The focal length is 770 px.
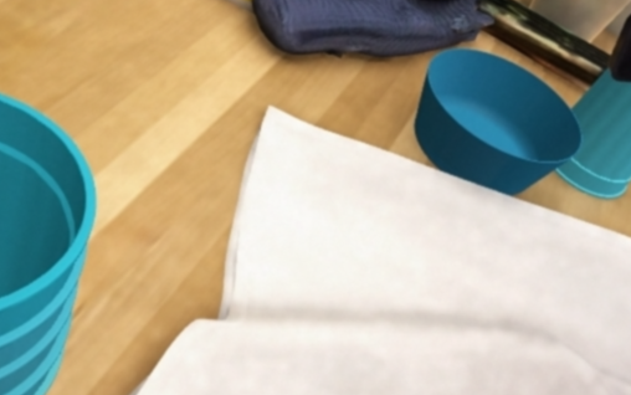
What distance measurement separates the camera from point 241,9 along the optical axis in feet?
1.970

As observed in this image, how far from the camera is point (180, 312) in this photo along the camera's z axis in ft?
1.302

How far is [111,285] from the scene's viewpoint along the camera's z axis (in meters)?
0.392

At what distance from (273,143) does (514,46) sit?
1.020ft

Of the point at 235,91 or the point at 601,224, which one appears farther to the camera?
the point at 601,224

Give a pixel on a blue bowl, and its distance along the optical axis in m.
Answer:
[504, 137], 0.602 m

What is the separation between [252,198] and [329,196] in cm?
5.3

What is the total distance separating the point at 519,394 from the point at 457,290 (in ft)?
0.242

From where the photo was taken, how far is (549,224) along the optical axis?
0.539 m

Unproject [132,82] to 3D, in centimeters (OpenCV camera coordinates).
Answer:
(-12.0, -7.5, 49.9)

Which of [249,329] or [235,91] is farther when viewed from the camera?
[235,91]

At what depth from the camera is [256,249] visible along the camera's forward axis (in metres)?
0.440

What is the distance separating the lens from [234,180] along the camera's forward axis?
47.3cm

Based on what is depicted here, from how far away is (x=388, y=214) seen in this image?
0.500 m

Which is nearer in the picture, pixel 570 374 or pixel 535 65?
pixel 570 374

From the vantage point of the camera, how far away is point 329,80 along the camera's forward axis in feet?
1.901

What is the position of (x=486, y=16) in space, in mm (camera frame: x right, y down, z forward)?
(141, -150, 645)

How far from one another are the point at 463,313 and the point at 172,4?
1.013 feet
